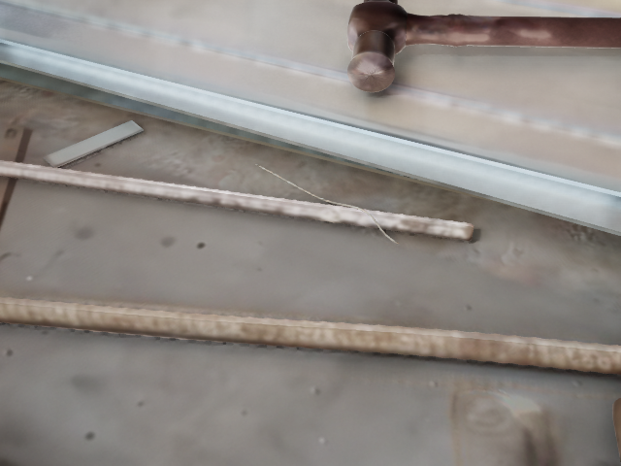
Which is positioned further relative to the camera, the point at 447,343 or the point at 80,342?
the point at 80,342

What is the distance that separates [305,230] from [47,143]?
270mm

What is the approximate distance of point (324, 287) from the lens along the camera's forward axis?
1.766ft

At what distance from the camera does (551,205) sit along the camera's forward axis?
48.4cm

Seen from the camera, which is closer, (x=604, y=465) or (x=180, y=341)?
(x=604, y=465)

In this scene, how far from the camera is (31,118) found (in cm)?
71.1

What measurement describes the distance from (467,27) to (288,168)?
185 mm

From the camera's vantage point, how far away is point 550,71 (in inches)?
22.27

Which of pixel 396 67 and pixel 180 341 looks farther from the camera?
pixel 396 67

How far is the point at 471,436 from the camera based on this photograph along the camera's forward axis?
1.469ft

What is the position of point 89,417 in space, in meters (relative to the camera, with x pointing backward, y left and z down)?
(-0.472, 0.140, 0.117)

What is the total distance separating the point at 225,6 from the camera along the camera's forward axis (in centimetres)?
66.7

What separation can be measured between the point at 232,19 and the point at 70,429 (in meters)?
0.370

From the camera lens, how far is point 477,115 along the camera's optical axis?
53.8 cm

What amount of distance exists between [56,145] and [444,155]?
36.3 cm

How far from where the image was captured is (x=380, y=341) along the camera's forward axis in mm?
482

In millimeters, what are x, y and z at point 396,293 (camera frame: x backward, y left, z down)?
(-530, -61, 43)

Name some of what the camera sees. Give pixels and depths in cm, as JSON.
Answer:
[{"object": "long thin brown rod", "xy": [385, 341], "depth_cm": 48.1}, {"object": "small grey metal strip", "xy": [68, 158], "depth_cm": 65.8}, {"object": "ball peen hammer", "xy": [373, 28], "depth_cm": 55.7}]
